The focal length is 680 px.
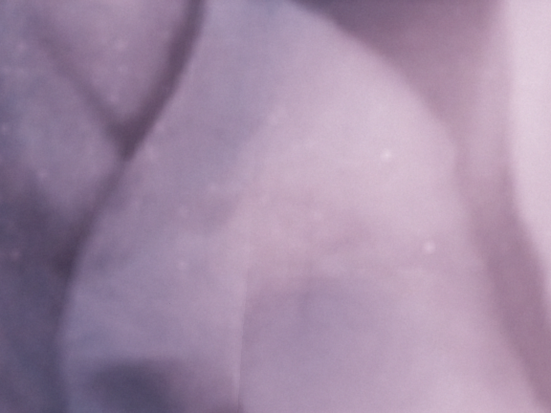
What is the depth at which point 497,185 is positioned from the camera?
0.11 meters

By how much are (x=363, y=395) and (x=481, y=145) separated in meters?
0.04

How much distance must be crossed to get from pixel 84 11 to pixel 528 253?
0.08m

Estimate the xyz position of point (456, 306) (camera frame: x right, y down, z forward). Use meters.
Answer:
(0.028, 0.016, 0.107)

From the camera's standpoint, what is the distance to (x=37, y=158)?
3.89 inches

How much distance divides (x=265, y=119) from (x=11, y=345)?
49 mm

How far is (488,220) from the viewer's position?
10.8 cm

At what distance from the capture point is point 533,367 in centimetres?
10.7

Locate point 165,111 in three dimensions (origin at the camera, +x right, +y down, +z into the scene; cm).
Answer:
(-1.7, -1.4, 10.3)

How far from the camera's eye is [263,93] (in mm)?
98

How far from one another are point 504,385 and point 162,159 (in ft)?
0.21

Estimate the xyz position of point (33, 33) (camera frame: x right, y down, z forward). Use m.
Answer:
(-0.034, -0.024, 0.095)

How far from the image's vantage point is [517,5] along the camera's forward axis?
0.10 m

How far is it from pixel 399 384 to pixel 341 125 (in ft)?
0.13

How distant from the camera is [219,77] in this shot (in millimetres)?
102

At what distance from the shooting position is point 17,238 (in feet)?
0.33

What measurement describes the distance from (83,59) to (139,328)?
0.04 meters

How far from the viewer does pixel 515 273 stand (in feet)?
0.35
